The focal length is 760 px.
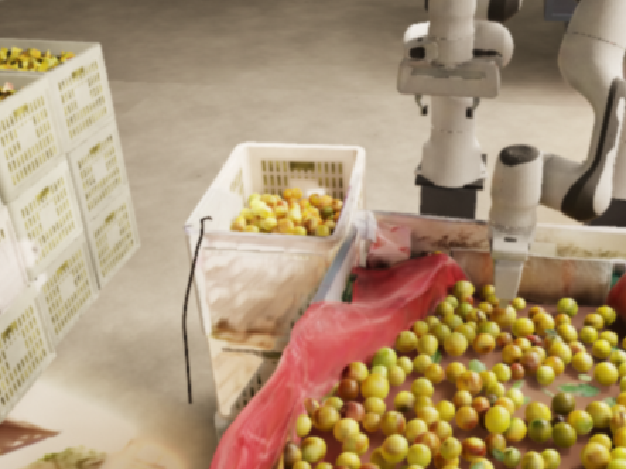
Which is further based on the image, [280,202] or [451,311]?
[280,202]

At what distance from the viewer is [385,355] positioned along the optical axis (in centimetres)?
132.4

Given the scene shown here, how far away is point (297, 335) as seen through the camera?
1.229 metres

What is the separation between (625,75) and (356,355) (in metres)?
0.903

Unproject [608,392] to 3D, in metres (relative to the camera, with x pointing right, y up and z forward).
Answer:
(0.507, -0.271, 1.274)

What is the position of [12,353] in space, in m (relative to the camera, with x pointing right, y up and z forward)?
(-0.911, -0.362, 2.366)

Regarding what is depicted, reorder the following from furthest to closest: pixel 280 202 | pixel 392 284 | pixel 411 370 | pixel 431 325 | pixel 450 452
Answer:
pixel 280 202
pixel 392 284
pixel 431 325
pixel 411 370
pixel 450 452

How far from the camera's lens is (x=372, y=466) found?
3.542 feet

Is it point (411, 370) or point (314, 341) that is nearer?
point (314, 341)

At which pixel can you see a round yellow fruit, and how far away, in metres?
[601, 456], 1.077 metres

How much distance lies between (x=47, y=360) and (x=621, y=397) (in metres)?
1.921

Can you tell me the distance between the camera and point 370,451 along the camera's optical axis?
1161mm

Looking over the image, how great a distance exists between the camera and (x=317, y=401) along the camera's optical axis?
4.131ft

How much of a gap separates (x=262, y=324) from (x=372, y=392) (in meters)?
0.564

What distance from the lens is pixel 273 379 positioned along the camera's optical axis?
3.629 feet

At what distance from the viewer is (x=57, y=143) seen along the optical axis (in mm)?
2598

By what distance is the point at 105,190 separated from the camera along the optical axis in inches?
115.57

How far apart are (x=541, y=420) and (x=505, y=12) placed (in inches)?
29.89
